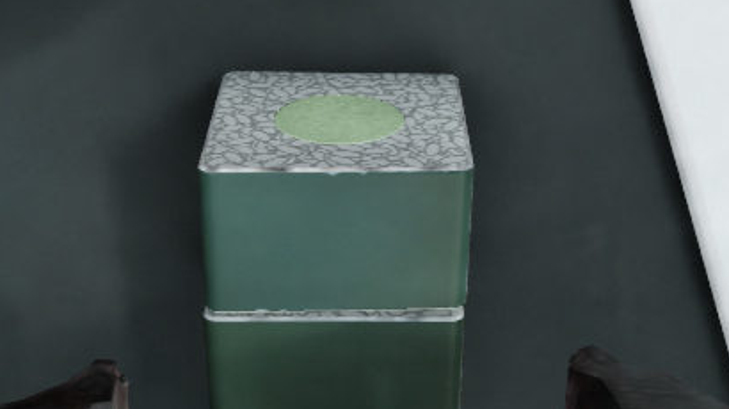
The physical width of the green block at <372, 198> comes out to 0.036 meters.
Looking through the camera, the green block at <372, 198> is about 0.156 meters away.
